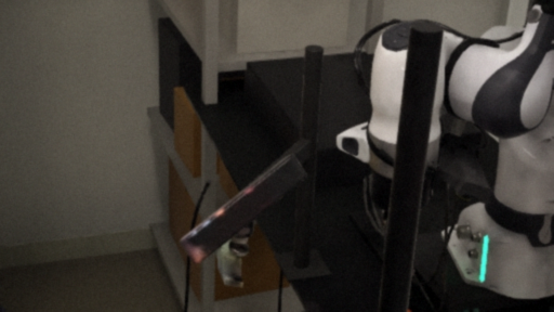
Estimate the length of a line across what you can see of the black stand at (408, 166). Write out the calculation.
True span ≈ 2.7 cm
Endpoints: (393, 165), (425, 169)
Span in the image = sqrt((425 - 393)^2 + (169 - 165)^2) = 32 px
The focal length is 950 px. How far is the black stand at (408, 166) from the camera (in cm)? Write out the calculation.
Distance from the camera = focal length * true span / span in the image = 950 * 2.7 / 32 = 80.2 cm
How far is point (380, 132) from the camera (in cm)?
114.2
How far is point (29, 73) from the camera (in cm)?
277.3
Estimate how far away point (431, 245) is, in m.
1.564
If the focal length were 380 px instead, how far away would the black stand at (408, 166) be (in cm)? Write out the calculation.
Distance from the camera = focal length * true span / span in the image = 380 * 2.7 / 32 = 32.1 cm
